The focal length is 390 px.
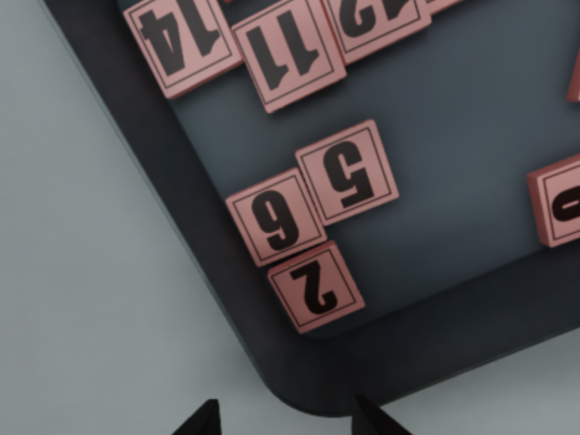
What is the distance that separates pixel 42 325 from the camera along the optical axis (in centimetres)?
16.9

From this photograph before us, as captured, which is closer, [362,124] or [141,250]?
[362,124]

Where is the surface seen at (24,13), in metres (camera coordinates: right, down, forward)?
(-0.096, -0.073, 0.141)

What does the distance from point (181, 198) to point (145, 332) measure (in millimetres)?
79

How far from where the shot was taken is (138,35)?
0.438ft

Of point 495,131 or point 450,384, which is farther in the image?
point 450,384

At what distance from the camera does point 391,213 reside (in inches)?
6.13

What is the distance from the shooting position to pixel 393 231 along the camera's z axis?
15.8cm

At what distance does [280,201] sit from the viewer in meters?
0.147

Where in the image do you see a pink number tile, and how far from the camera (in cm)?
[301, 291], 15.6 cm

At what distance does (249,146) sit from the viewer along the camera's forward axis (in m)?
0.149

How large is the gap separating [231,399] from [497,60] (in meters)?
0.178

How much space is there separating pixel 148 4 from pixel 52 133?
0.062 metres

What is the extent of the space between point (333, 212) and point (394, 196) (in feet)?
0.075

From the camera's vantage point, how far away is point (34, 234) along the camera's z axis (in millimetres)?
160

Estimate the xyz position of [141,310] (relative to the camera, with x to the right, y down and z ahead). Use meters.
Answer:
(-0.066, 0.042, 0.169)

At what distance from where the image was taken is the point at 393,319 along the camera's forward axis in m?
0.164
